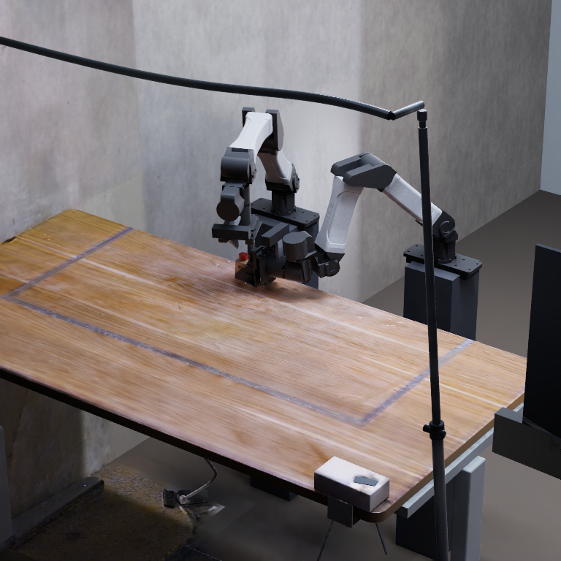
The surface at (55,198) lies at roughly 4.6 metres from the camera.
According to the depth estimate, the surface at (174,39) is 4.9 metres from the camera.
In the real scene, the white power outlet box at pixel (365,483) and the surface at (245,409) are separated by 0.4 metres, point to point.
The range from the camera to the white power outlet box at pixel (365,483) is 3.4 metres.
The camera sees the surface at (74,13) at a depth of 4.5 metres.
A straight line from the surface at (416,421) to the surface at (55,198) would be 1.4 metres long.
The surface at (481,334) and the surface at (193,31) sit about 1.6 metres from each other.
